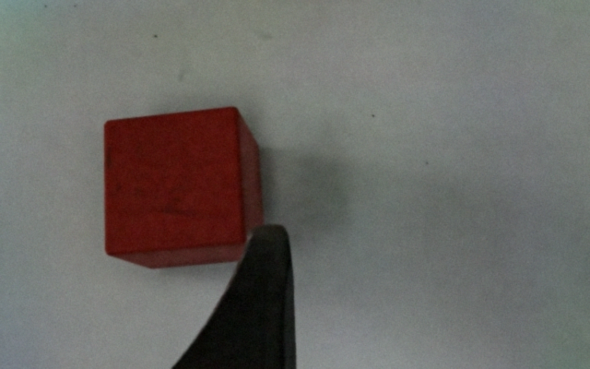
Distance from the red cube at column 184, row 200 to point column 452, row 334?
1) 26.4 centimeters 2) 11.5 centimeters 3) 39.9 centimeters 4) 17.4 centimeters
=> 2
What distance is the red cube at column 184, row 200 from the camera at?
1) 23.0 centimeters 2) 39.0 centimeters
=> 1
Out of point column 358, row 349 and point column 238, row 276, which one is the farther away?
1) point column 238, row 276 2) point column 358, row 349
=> 2
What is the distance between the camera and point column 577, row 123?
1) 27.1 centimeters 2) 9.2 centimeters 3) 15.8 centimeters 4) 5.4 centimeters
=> 1
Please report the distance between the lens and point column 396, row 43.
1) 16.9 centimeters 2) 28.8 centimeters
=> 2
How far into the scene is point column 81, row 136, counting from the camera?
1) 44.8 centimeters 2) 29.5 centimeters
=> 2
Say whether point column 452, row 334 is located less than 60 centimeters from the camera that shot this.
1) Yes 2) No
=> 1
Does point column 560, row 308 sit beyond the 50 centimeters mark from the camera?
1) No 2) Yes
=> 1
